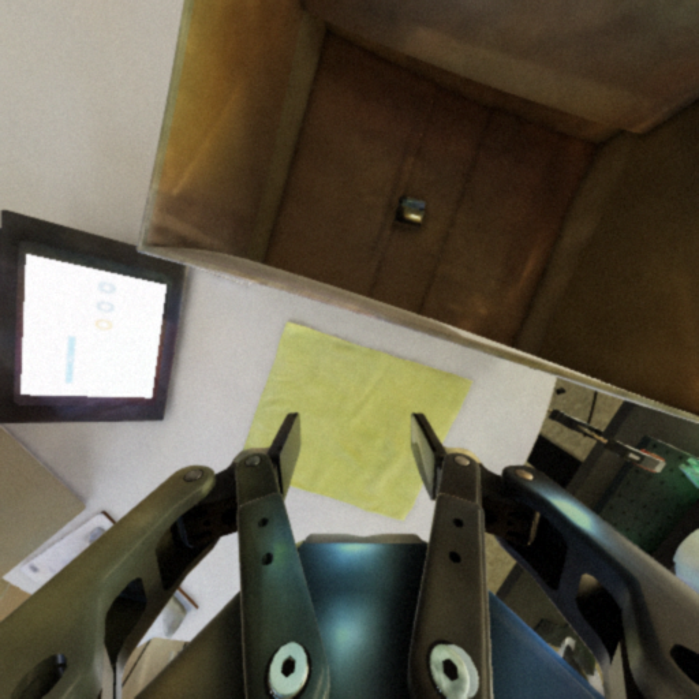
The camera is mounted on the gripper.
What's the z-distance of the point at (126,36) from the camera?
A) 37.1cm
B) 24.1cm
A) 37.1cm

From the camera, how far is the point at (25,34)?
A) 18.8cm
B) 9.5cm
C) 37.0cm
C) 37.0cm

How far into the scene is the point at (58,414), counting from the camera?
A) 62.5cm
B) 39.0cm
B) 39.0cm

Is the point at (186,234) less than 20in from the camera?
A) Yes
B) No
A) Yes

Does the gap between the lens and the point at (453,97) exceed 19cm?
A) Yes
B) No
A) Yes

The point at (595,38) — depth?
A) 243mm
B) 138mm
A) 243mm

